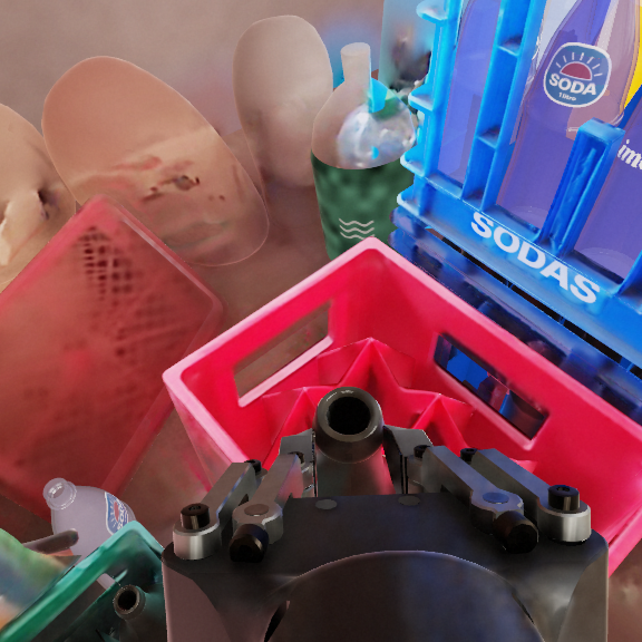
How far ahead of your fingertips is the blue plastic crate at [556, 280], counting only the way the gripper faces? Looks like 0.358 metres.
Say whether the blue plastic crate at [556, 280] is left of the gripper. no
